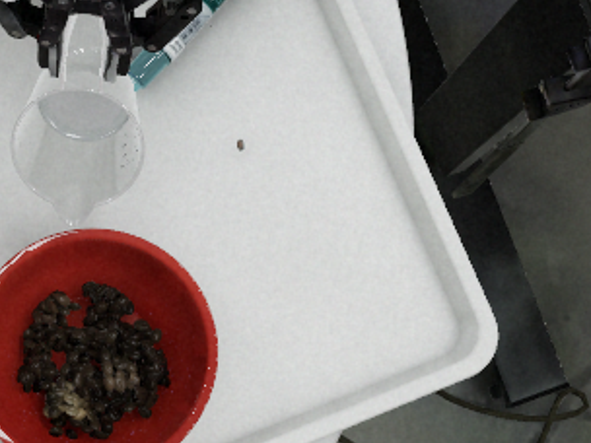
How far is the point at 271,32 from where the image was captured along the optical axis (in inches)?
47.00

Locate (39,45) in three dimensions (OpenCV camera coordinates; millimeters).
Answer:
(-153, -105, 992)

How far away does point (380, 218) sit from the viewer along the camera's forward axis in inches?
46.54

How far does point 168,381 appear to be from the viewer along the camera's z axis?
3.697ft

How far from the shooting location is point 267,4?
1.197 m

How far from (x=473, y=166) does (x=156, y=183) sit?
0.787 metres

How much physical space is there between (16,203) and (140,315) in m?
0.117

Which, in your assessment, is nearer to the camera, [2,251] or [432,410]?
[2,251]

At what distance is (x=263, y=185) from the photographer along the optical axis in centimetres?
117.5

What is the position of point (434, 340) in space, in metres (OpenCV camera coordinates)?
(0.097, 0.083, 1.173)

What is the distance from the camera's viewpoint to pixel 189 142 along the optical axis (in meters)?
1.173

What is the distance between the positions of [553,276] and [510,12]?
1.737 ft

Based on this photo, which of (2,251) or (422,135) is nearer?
(2,251)

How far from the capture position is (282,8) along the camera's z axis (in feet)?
3.930

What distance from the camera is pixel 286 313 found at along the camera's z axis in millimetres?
1162

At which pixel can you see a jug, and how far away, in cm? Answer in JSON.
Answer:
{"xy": [76, 119], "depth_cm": 111.4}

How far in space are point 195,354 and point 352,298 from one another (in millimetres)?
125
